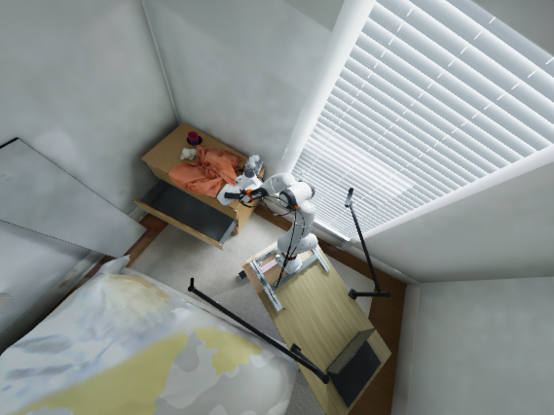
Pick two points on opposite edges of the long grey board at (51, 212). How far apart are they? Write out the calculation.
Real size ≈ 35.6 cm
Endpoints: (38, 232), (75, 179)
Size in pixels = √((75 - 38)² + (232 - 179)²) = 65 px
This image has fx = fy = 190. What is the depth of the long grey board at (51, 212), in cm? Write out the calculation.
Distance from the camera = focal length · real size / size in pixels = 190 · 35.6 / 65 = 104.1 cm
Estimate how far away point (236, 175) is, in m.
1.58
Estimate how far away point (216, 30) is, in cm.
100.1
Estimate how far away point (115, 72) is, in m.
1.09
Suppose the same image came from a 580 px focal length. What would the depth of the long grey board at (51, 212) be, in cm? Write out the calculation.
Distance from the camera = focal length · real size / size in pixels = 580 · 35.6 / 65 = 317.7 cm
